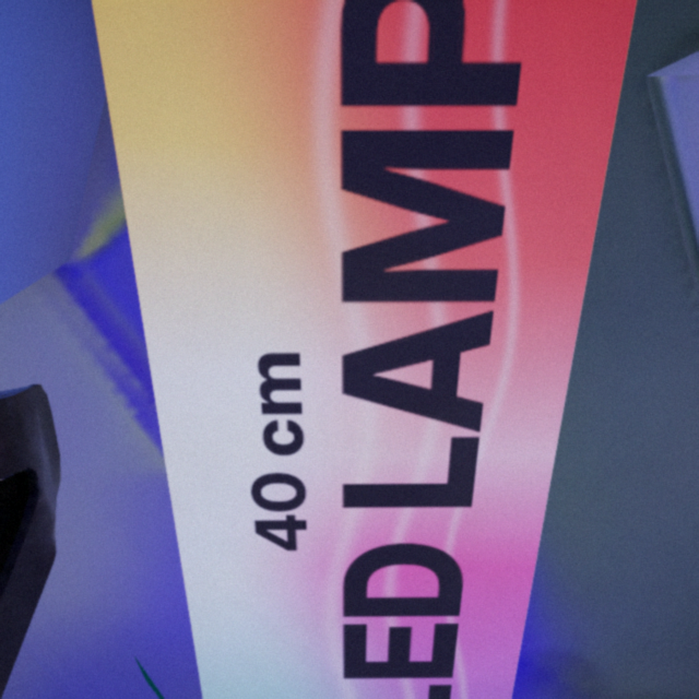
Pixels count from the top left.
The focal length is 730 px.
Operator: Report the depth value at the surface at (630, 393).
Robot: around 21.9 centimetres
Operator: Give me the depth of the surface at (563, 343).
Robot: around 12.7 centimetres
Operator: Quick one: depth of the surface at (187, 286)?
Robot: around 12.1 centimetres
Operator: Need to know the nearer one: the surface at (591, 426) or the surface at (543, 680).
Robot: the surface at (591, 426)
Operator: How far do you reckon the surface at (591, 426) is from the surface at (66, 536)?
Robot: around 17.0 centimetres
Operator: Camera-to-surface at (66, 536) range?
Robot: around 23.5 centimetres
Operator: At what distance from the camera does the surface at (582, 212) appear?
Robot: around 11.5 centimetres
